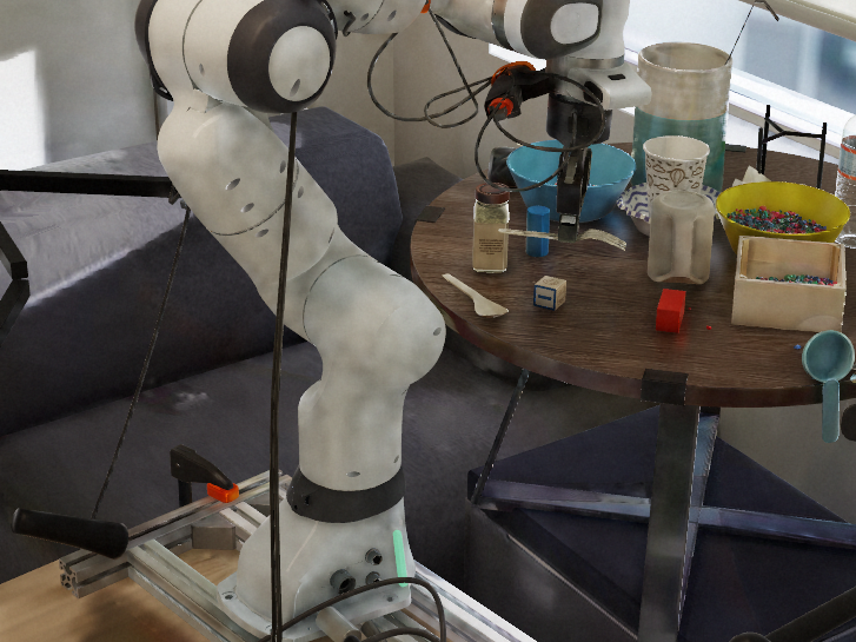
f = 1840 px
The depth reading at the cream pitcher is 7 ft.
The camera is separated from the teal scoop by 7 ft.
